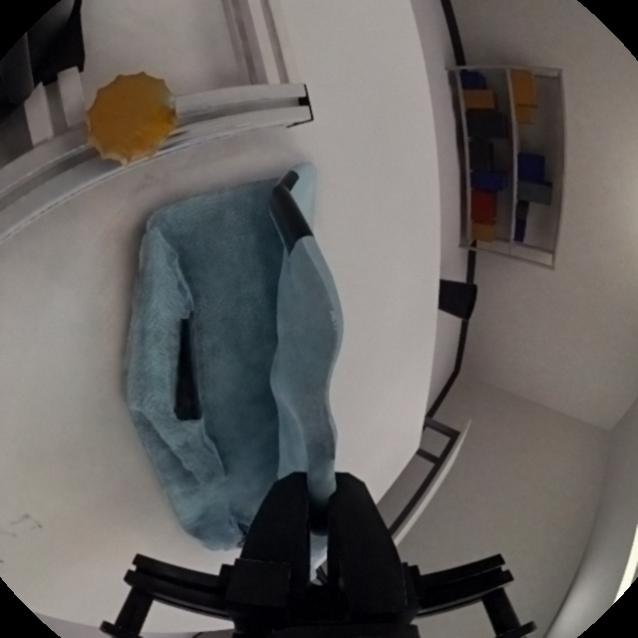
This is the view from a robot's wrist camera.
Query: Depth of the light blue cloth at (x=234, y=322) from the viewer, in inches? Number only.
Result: 5.4
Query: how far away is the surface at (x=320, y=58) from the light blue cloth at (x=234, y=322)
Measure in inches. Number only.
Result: 6.6
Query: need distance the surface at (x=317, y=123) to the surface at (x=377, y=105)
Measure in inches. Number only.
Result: 2.8
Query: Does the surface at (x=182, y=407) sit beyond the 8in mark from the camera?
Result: Nope
